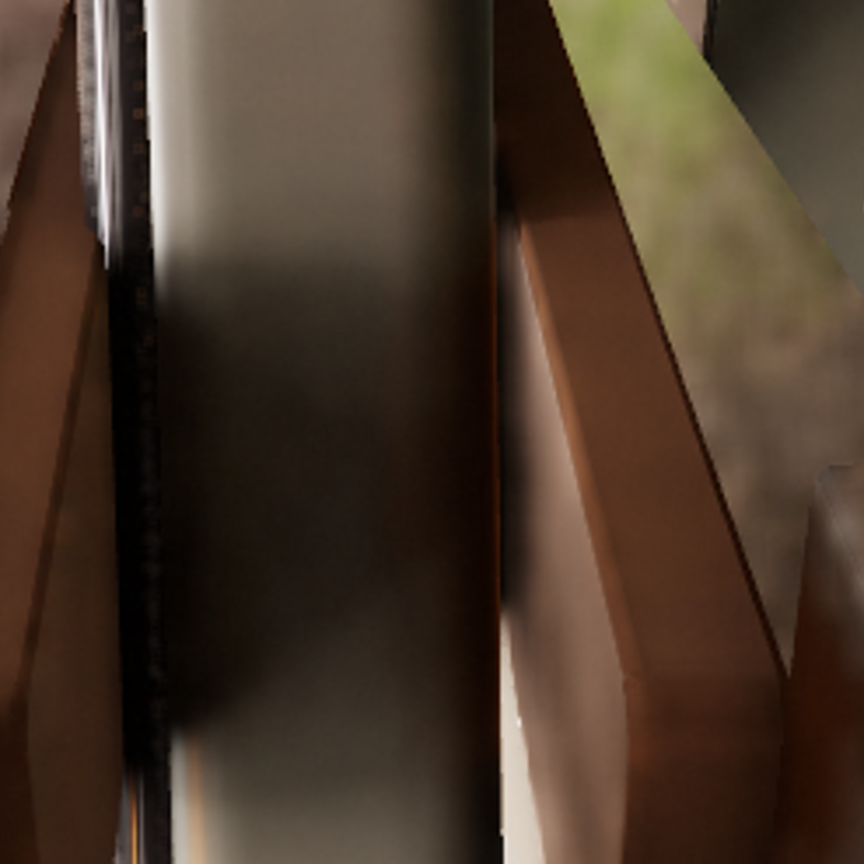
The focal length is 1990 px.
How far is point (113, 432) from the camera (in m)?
0.058
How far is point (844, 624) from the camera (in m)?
0.034
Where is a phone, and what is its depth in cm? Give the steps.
Location: (316, 613)
Endpoints: (105, 253), (496, 246)
Size in the image = √((496 − 105)² + (253 − 246)²) = 391 px
Actual size ≈ 1.1 cm
Depth = focal length × actual size / size in the image = 1990 × 1.1 / 391 = 5.6 cm
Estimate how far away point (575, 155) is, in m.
0.062
